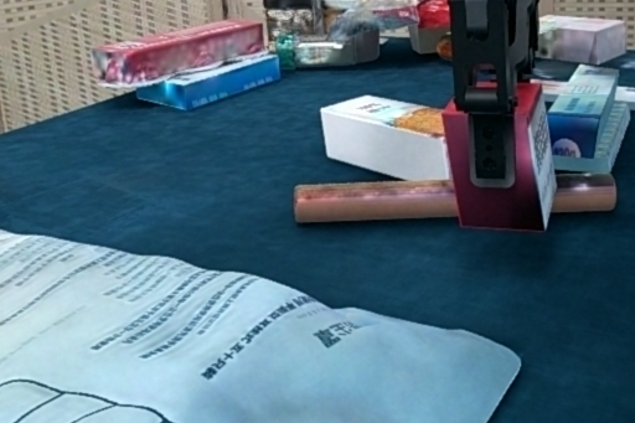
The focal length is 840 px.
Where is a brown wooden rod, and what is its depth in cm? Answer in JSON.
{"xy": [309, 209], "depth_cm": 53.5}
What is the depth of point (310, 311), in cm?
36.3
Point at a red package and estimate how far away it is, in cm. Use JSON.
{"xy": [194, 45], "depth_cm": 89.6}
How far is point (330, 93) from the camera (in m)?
0.874
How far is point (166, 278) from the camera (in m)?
0.382
